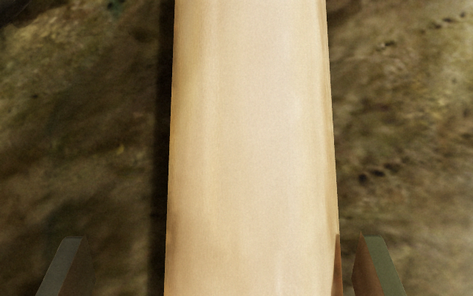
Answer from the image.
For alignment with the spot at x=50, y=45, the direction of travel is left.
Depth-wise, along the approach, the spot at x=37, y=203 lies in front of the fingers by 58 millimeters.
To bring the tool in line with the spot at x=37, y=203, nudge it left.
The distance from the fingertips to the spot at x=157, y=56 is 113 millimeters.
